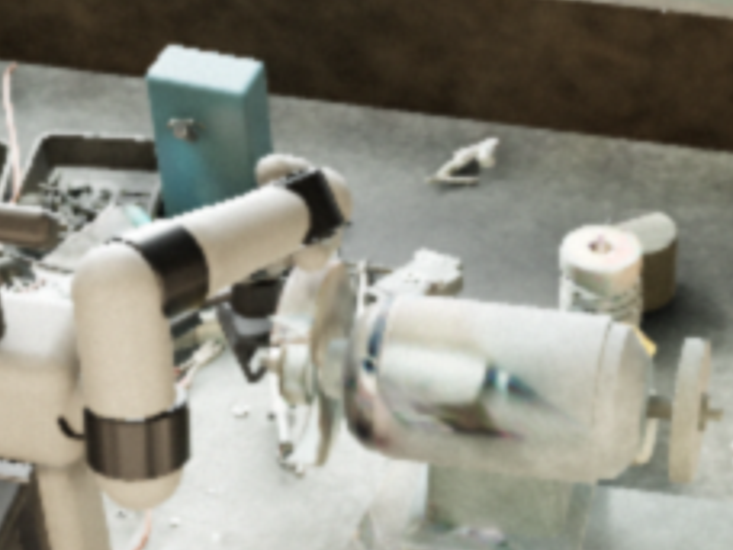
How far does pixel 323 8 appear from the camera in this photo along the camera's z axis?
3.499 metres

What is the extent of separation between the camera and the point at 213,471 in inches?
121.04

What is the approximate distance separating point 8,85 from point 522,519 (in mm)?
1081

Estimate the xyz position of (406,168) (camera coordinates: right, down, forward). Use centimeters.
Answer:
(5.1, -13.5, 349.0)

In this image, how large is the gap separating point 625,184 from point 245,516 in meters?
0.738

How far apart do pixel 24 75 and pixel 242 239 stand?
1.244 meters

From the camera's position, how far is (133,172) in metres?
3.505

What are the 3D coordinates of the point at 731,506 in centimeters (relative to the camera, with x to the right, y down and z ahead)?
(39.6, 25.2, 294.8)

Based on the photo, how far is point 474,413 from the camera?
2773 mm

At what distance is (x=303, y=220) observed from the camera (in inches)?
101.91

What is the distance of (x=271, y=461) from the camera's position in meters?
3.075

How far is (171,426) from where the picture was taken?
246.1 cm

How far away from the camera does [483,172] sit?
3478 millimetres

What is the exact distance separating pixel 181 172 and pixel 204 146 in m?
0.058

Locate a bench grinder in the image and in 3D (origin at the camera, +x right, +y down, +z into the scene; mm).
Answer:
[470, 403], at (106, 130, 2771)
